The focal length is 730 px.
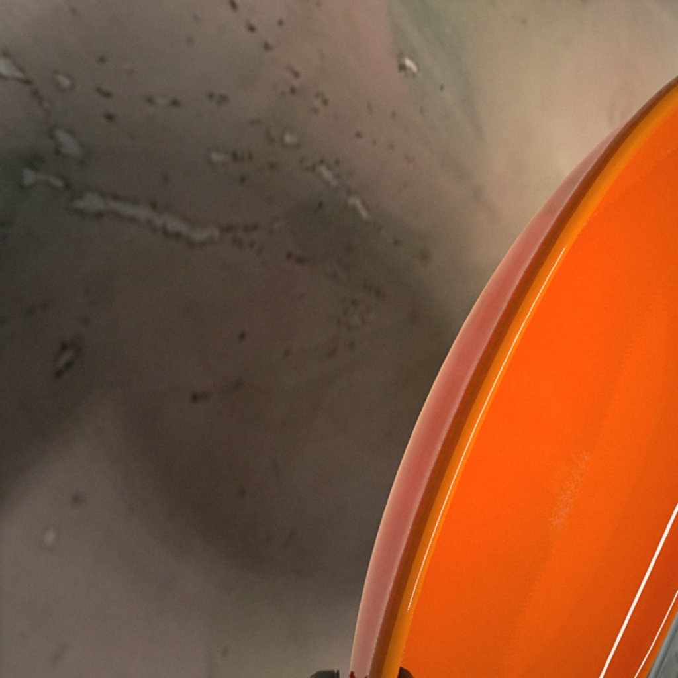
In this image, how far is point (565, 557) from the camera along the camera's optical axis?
6.17 inches

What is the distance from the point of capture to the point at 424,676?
11.7 centimetres

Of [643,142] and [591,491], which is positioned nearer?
[643,142]

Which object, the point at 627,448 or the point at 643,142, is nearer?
the point at 643,142

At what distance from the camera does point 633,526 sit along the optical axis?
18.2cm

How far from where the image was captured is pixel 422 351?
201 mm

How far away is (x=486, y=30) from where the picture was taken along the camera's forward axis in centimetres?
20.8

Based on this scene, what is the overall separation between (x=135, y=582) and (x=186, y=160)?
9.1cm

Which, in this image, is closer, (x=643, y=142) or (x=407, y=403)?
(x=643, y=142)

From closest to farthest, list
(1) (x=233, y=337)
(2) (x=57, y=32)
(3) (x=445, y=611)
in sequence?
(3) (x=445, y=611) < (2) (x=57, y=32) < (1) (x=233, y=337)

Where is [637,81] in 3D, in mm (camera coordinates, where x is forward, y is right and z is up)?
(253, 104, 90)

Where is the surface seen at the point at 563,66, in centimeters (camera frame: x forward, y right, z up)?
(22.9, 7.1, 8.6)

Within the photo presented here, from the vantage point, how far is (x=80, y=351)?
146 mm

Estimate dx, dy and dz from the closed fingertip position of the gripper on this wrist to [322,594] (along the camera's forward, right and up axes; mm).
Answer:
(91, -7, -17)

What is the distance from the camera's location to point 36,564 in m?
0.14

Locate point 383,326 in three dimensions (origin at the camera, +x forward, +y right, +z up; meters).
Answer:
(0.192, 0.012, 0.003)

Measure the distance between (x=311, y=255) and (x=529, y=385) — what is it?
76 millimetres

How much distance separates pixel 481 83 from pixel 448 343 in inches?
2.96

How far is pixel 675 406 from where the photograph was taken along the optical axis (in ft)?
0.58

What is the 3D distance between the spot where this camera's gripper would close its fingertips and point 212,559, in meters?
0.08

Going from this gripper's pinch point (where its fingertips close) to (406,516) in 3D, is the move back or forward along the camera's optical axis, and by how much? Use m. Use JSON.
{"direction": "back", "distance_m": 0.020}

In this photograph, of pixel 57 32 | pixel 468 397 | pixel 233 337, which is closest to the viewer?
pixel 468 397

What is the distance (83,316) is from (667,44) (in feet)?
0.76

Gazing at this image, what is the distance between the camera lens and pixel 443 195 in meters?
0.20

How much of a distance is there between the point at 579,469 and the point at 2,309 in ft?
0.38

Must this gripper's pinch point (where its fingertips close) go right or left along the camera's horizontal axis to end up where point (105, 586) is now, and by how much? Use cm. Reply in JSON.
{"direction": "left", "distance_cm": 5.1}

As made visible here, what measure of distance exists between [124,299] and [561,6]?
167mm
